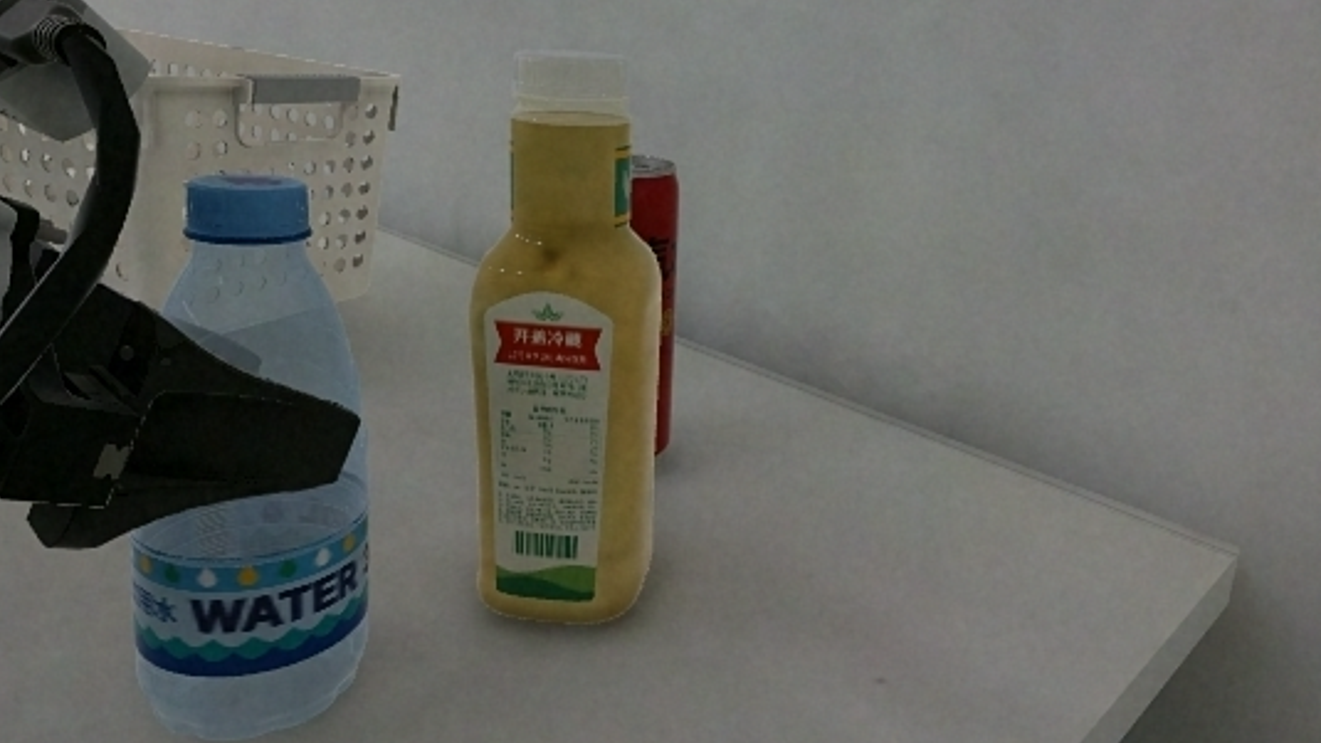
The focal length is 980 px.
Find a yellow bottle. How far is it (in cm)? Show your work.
Pixel: (576, 440)
Edges: (552, 621), (574, 99)
Size in pixels = √((574 - 552)² + (621 - 99)²) = 522 px
Real size ≈ 18.7 cm
Depth = focal length × real size / size in pixels = 980 × 18.7 / 522 = 35.1 cm
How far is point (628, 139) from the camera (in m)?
0.341
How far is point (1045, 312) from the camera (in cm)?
48.2
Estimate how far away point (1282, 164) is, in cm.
40.2
